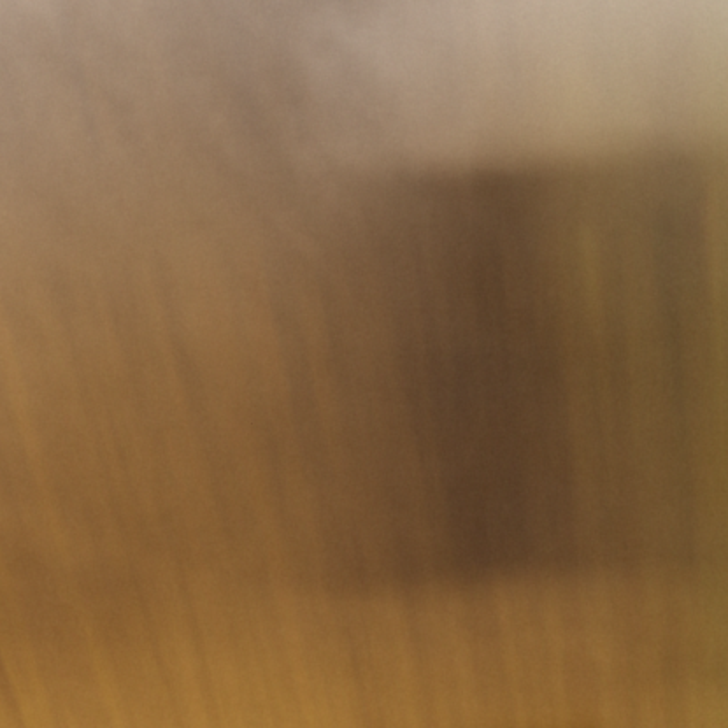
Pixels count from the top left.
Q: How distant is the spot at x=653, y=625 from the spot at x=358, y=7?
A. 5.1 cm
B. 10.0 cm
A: B
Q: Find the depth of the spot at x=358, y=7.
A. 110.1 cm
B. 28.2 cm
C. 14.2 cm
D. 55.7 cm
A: C
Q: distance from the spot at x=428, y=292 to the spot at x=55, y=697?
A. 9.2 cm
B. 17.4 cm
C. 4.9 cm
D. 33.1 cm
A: A
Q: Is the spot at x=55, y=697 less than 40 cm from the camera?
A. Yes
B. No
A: A
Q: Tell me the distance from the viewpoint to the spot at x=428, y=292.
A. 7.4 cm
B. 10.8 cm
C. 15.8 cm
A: C
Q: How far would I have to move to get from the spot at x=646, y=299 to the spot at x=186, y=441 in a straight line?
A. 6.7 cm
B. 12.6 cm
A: A
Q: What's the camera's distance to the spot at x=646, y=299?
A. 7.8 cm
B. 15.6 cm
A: B
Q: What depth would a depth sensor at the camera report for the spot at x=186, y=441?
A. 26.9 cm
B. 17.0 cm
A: B
